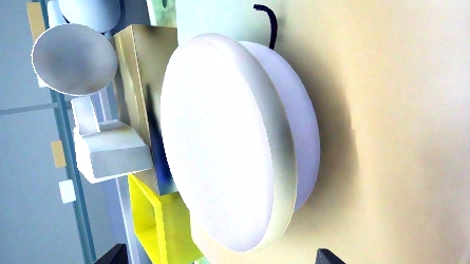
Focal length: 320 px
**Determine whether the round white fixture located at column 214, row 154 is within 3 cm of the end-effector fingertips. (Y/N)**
N

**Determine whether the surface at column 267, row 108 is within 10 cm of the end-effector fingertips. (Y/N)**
Y

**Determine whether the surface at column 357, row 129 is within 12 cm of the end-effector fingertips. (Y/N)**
Y

